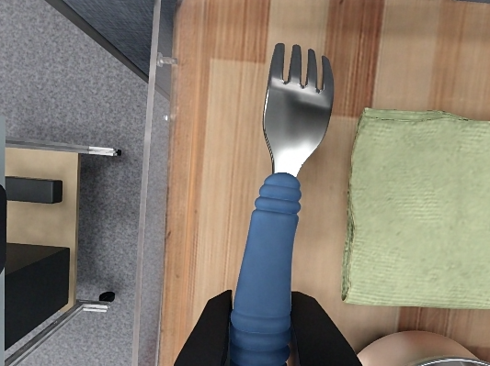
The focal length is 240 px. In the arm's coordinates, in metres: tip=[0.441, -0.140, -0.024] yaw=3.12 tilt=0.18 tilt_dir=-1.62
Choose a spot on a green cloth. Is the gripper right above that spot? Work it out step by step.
Green cloth: pixel (465, 248)
Spot straight below the gripper: (256, 277)
Offset right in the image ≈ 0.110 m
Offset up in the image ≈ 0.021 m
Image right, in the arm's axes = (cos(yaw), sin(yaw)) = (cos(3.12), sin(3.12)) = (-1.000, 0.022)
Image up, in the arm's axes = (-sin(yaw), cos(yaw)) = (-0.022, -1.000)
Move = offset right × image right + offset up × image up = 0.110 × (-1.000, 0.022) + 0.021 × (-0.022, -1.000) = (-0.110, -0.019) m
Goal = tip + move = (0.441, -0.140) + (-0.110, -0.019) = (0.331, -0.159) m
Distance to move = √((-0.110)² + (-0.019)²) = 0.112 m
Lined up (within 0.02 m)? 0.112 ≥ 0.02, so no
